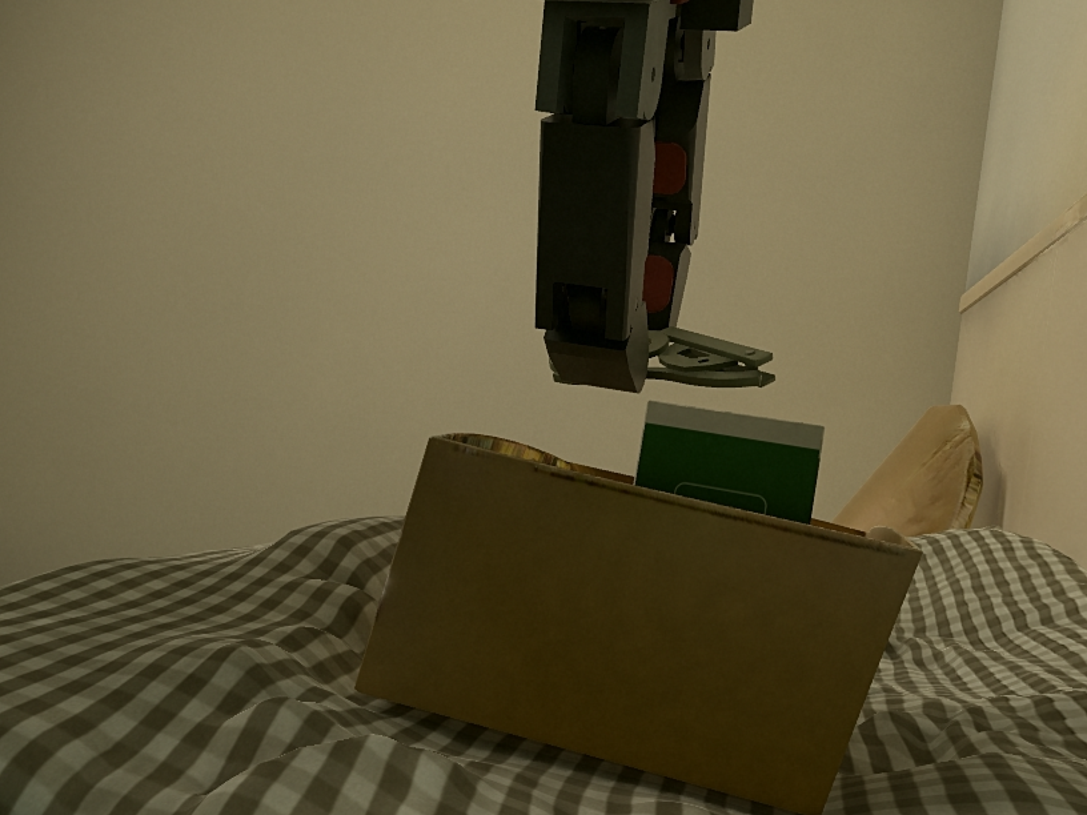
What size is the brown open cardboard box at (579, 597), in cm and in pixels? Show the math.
Physical size: about 18.0 cm
Edge pixels: (395, 547), (873, 678)
Apparent size = sqrt((873 - 395)^2 + (678 - 547)^2) = 496 px
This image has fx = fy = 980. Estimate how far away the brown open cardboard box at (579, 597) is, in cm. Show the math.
Depth = focal length * physical size / apparent size = 980 * 18.0 / 496 = 35.6 cm
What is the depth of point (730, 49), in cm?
221.2
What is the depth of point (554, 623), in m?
0.37
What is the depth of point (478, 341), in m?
2.40
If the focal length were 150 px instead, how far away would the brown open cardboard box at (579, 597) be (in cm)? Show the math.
Depth = focal length * physical size / apparent size = 150 * 18.0 / 496 = 5.4 cm
